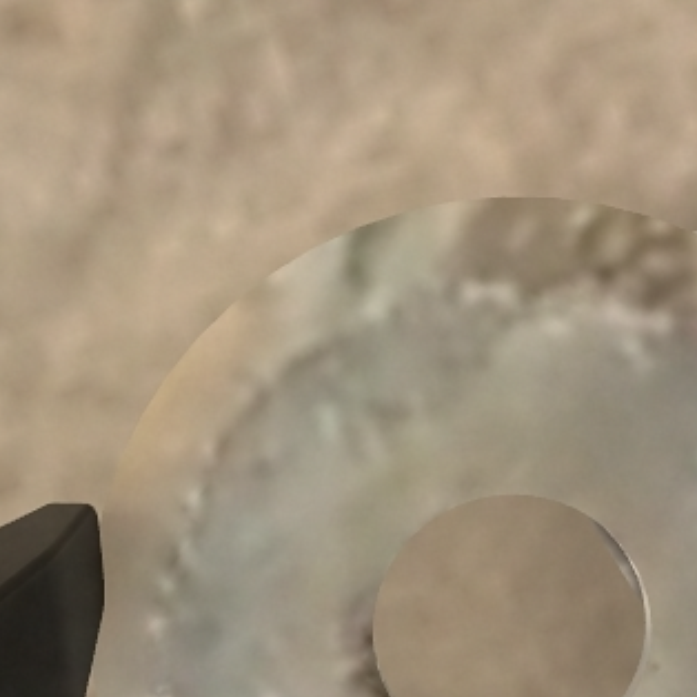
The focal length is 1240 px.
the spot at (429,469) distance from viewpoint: 4.3 in
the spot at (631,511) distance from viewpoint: 4.3 in
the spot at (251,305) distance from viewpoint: 4.4 in
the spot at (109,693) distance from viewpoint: 4.4 in
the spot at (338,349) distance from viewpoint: 4.4 in
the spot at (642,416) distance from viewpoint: 4.3 in
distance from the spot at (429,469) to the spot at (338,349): 0.5 in
